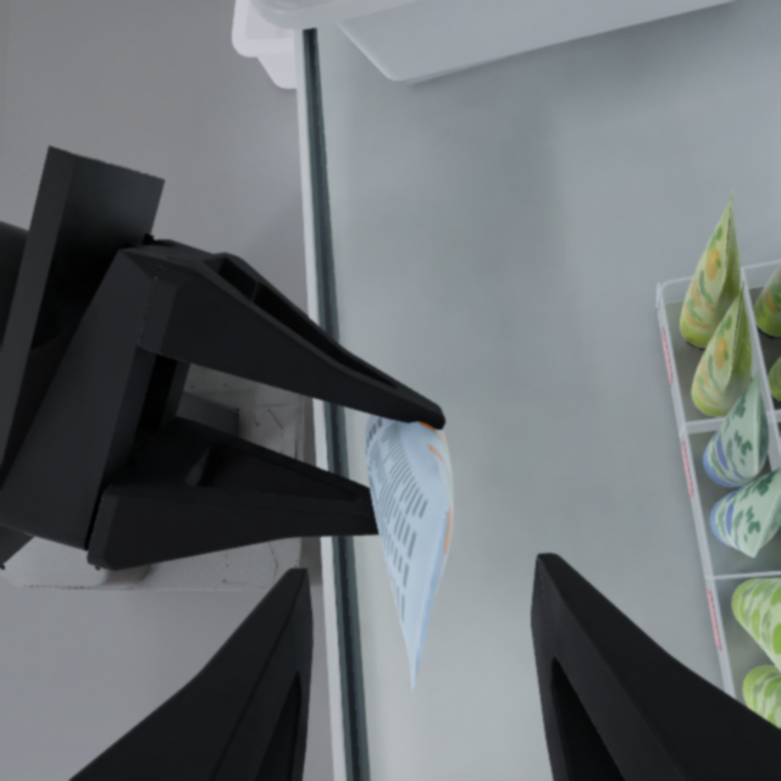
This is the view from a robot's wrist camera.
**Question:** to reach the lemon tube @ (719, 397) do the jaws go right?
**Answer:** Yes

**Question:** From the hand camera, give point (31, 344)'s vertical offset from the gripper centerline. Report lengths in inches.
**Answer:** 0.6 up

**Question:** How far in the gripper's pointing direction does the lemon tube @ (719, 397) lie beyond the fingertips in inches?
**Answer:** 6.9

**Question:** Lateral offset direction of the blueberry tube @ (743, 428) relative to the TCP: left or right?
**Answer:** right

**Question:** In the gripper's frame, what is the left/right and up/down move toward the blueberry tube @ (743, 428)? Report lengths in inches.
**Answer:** 4.7 to the right, then 2.1 down

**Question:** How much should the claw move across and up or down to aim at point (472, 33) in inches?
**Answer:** 1.5 to the right, then 2.5 up

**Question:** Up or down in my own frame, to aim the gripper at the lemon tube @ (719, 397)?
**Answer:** down

